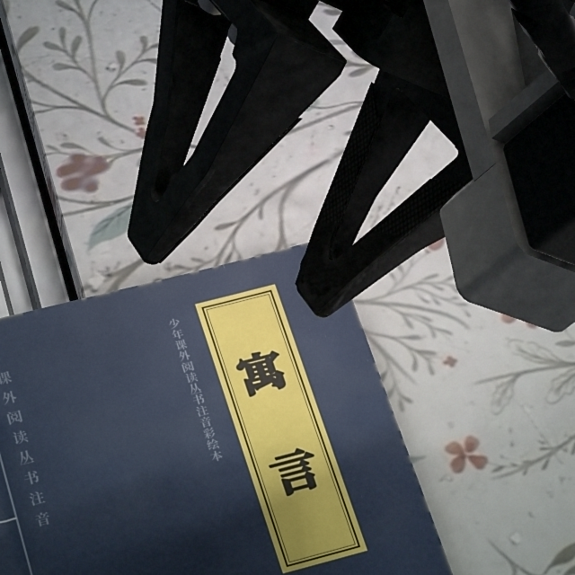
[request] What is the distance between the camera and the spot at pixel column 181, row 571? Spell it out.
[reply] Six hundred nine millimetres
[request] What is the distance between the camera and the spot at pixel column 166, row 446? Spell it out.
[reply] Six hundred twenty-eight millimetres
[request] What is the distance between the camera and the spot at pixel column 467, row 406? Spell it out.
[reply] Six hundred fifty-three millimetres
